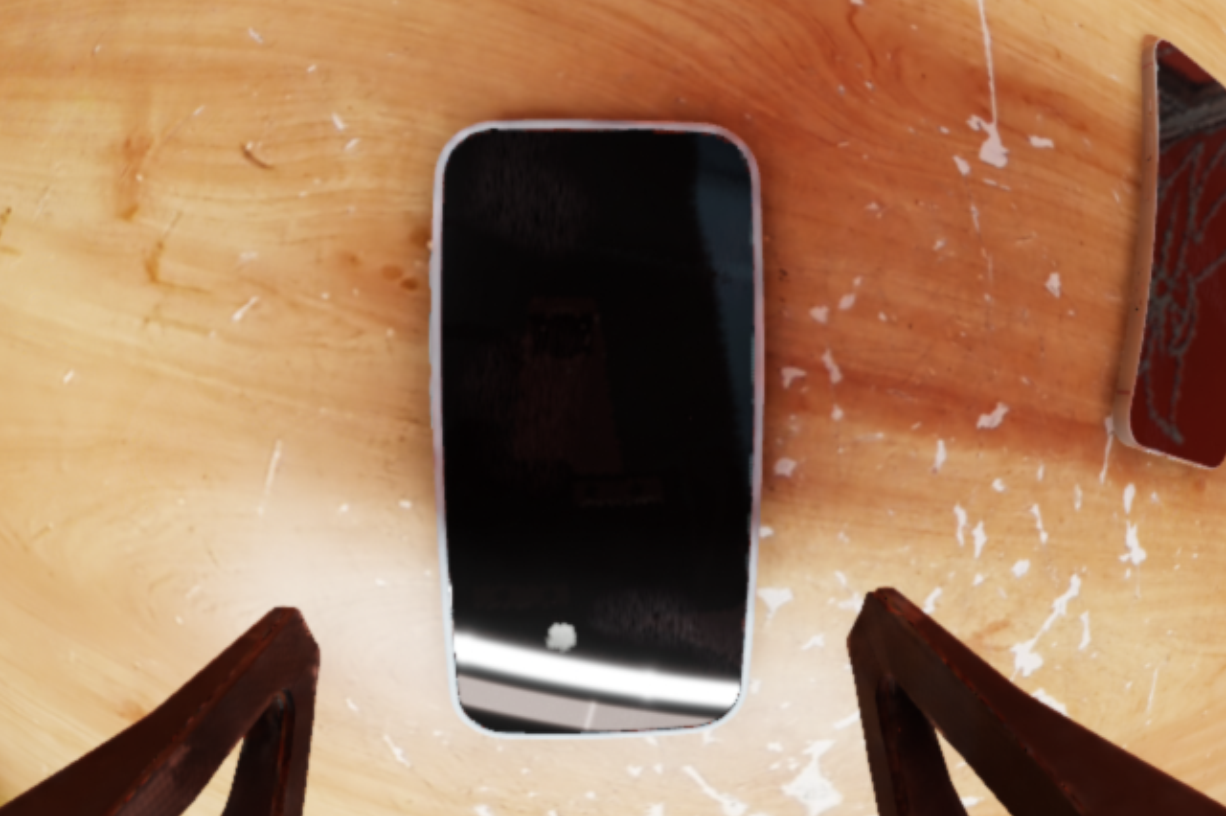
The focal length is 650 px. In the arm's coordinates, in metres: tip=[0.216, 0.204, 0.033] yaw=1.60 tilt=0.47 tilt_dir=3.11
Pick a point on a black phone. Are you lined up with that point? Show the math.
Black phone: at (554, 355)
Going straight down, the gripper lands at: (577, 552)
Error right in the image: about -0.004 m
Error up in the image: about 0.045 m
Image right, in the arm's axes = (cos(yaw), sin(yaw)) = (cos(1.60), sin(1.60)) = (-0.029, 1.000)
Image up, in the arm's axes = (-sin(yaw), cos(yaw)) = (-1.000, -0.029)
Move = error right * image right + error up * image up = -0.004 * (-0.029, 1.000) + 0.045 * (-1.000, -0.029) = (-0.045, -0.005) m
New position = tip + move = (0.216, 0.204) + (-0.045, -0.005) = (0.171, 0.199) m
Length of the move = sqrt((-0.045)^2 + (-0.005)^2) = 0.045 m
Lined up (within 0.02 m)? 0.045 >= 0.02, so no
